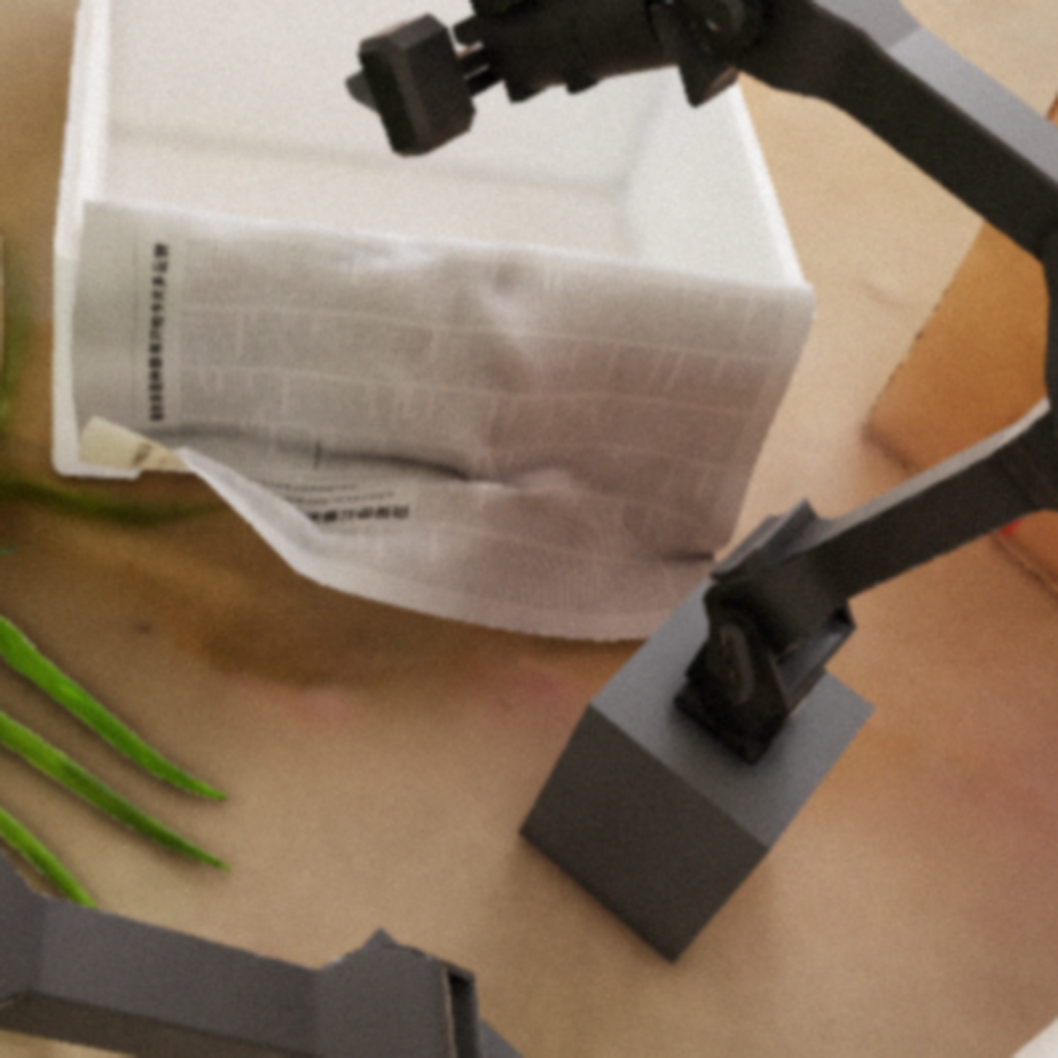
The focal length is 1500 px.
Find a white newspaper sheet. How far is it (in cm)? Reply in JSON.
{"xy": [506, 430], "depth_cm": 108.7}
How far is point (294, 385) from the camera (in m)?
1.07
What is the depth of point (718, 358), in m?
1.14
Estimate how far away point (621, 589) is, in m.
1.20
